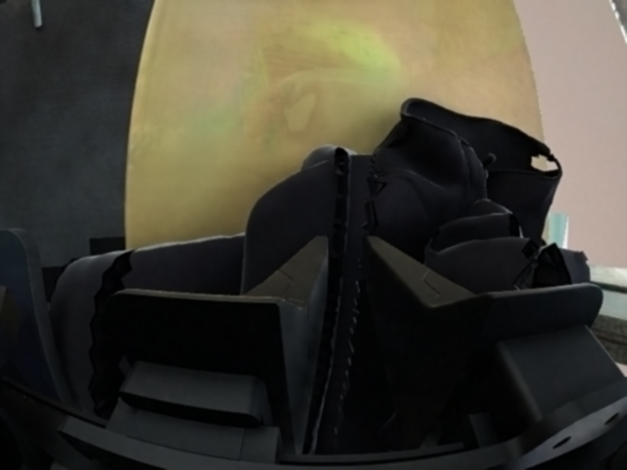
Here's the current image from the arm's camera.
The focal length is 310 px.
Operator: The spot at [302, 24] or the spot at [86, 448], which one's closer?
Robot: spot at [86, 448]
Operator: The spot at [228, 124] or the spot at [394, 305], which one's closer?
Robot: spot at [394, 305]
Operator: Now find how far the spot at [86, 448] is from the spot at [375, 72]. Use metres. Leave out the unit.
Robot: 0.275
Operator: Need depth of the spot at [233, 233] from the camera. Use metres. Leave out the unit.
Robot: 0.203
